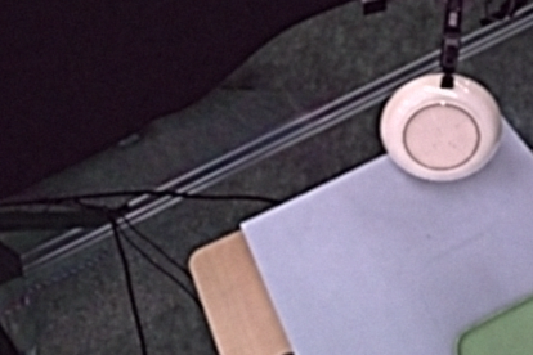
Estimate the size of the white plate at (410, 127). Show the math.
Real span ≈ 17.5 cm
Opposite edges: (381, 126), (501, 126)
Apparent span = 501 − 381 = 120 px
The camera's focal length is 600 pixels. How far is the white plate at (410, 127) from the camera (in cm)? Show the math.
Depth = focal length × real span / apparent span = 600 × 17.5 / 120 = 87.5 cm
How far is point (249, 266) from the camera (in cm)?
99.3
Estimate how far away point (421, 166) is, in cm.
92.4
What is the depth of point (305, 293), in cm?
93.1
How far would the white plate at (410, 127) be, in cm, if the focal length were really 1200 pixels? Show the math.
Depth = focal length × real span / apparent span = 1200 × 17.5 / 120 = 175.0 cm
